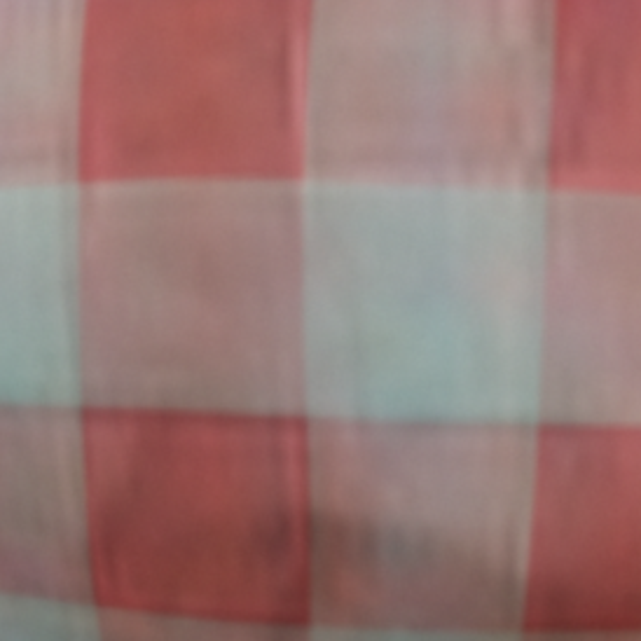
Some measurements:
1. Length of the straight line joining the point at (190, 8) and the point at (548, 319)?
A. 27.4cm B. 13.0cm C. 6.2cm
C.
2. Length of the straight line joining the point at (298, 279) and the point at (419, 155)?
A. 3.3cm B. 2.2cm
B.
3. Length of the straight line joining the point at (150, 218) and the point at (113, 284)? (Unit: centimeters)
1.0cm.
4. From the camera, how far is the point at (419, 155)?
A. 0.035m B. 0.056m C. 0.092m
C.
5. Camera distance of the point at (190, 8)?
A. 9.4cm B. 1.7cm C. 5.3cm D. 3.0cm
A.
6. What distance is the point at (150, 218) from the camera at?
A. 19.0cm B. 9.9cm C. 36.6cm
B.
